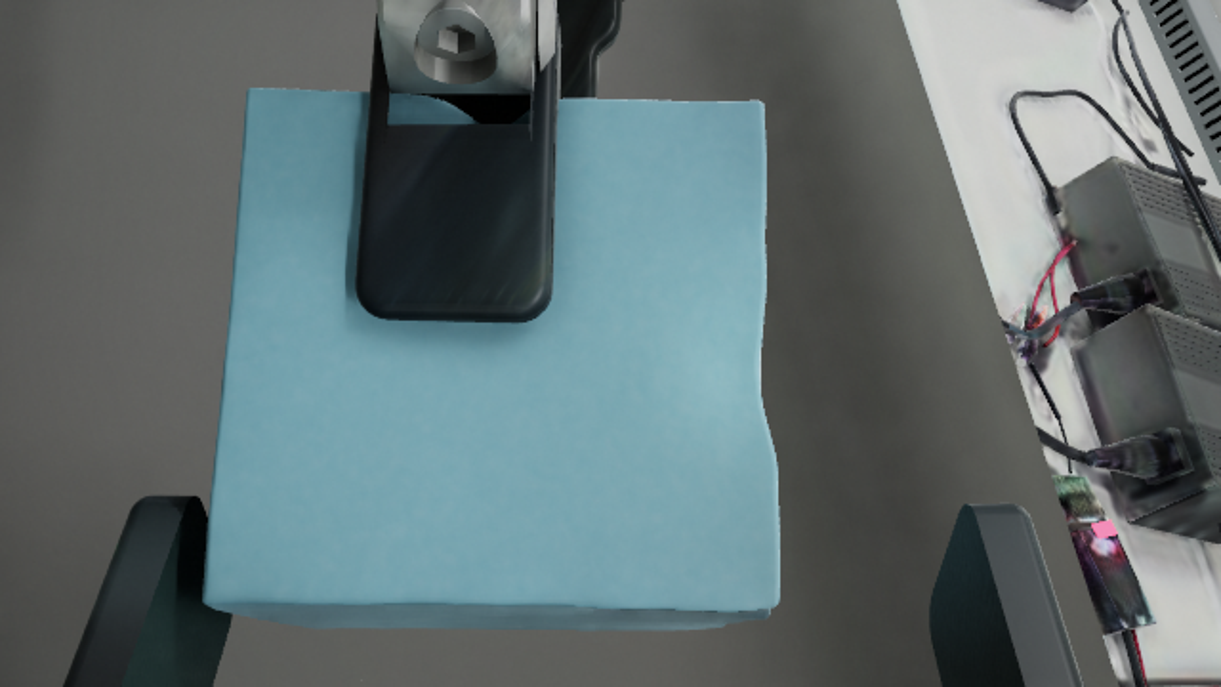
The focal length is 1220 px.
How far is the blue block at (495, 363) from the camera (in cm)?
13.4
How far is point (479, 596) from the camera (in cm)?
12.7
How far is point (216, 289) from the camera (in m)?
0.42
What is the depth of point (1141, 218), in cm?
77.5
